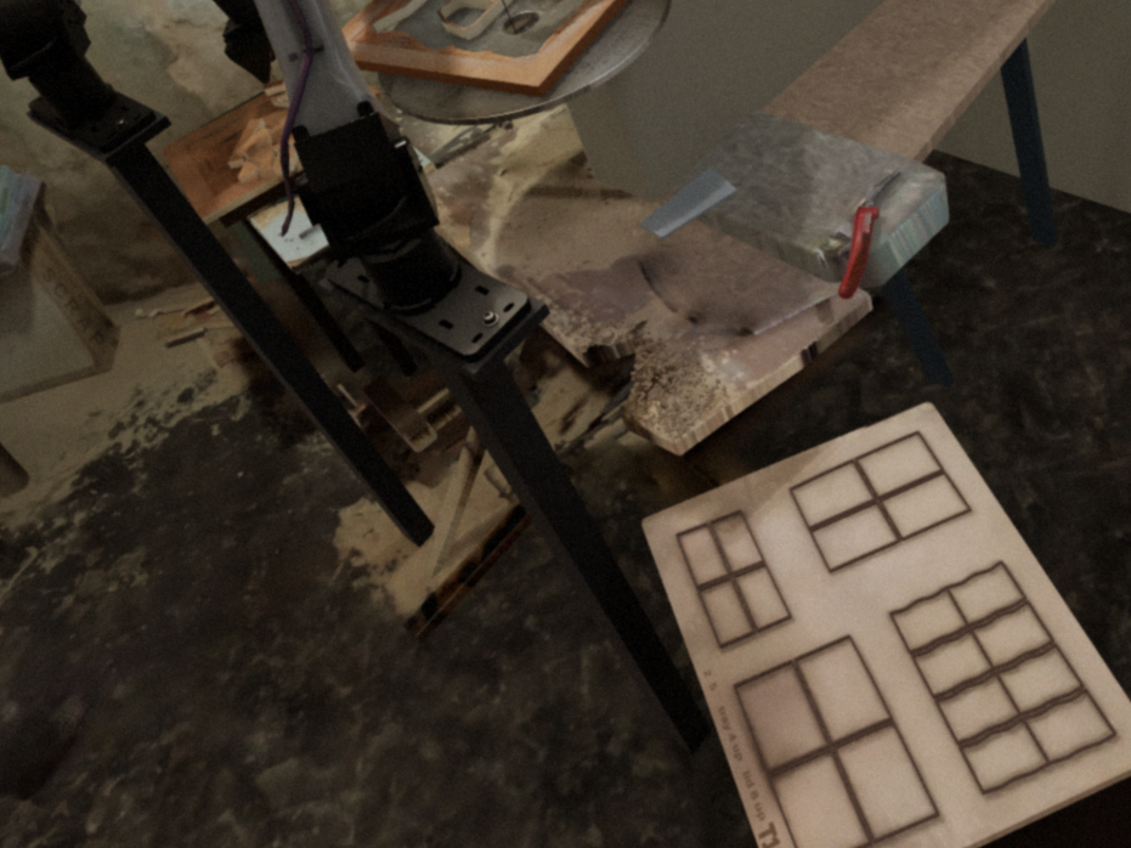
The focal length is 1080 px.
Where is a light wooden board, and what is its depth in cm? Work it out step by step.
Location: (931, 683)
Endpoints: (796, 454), (979, 847)
Size in the image = √((979 − 796)² + (847 − 454)²) = 434 px
Physical size ≈ 39.9 cm
Distance = focal length × physical size ÷ size in the image = 1080 × 39.9 ÷ 434 = 99.3 cm
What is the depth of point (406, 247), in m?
0.826
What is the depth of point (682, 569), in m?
1.072
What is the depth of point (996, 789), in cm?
87.3
